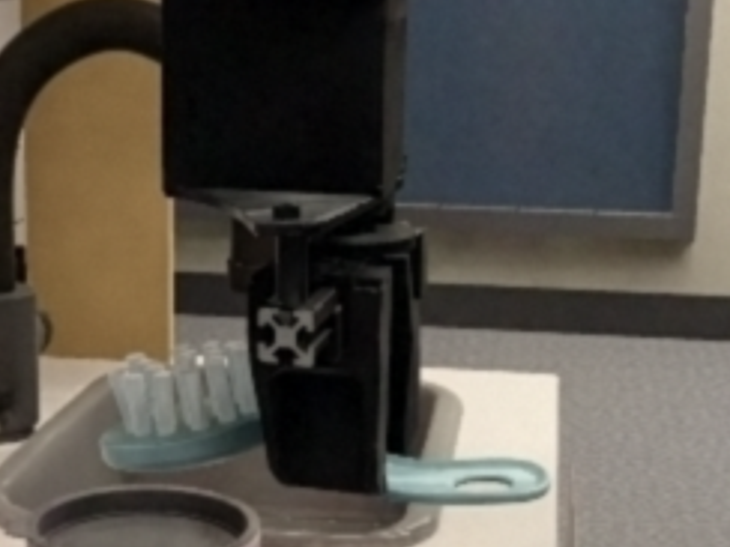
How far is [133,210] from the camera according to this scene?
864 mm

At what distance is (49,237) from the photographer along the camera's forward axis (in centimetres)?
87.2

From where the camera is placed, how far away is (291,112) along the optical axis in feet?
1.11

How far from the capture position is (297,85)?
0.34 metres

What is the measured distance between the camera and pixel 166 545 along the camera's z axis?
471mm

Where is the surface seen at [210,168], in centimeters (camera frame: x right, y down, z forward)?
(-3.1, -2.1, 34.5)

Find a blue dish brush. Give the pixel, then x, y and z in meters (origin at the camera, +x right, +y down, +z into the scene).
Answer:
[231,434], at (-0.028, 0.034, 0.354)

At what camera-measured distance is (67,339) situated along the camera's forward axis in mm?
882

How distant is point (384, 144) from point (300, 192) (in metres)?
0.02

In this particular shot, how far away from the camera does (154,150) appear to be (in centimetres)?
85.7

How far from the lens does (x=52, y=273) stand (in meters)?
0.88

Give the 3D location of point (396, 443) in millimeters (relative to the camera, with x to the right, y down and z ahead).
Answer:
(7, 38, 375)

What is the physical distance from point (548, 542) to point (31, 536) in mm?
241

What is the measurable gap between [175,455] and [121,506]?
0.15 meters
